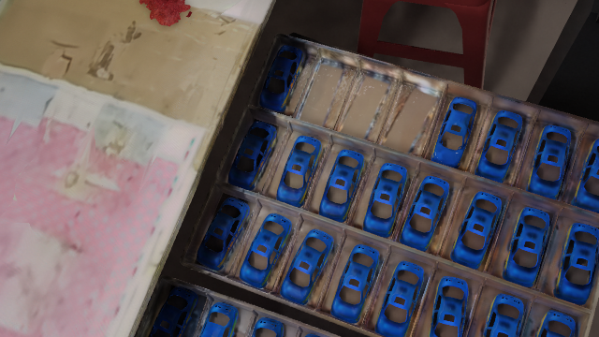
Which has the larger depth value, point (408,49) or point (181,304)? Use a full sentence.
As for point (408,49) and point (181,304), the farther away is point (408,49).
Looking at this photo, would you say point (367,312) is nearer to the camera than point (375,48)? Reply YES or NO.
YES
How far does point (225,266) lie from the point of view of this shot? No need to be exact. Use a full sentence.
The picture puts point (225,266) at a depth of 1.10 meters.
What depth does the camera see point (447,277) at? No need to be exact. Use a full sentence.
By my estimate, point (447,277) is 1.02 meters from the camera.
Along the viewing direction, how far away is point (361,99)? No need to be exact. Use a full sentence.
Point (361,99) has a depth from the camera of 1.15 meters.
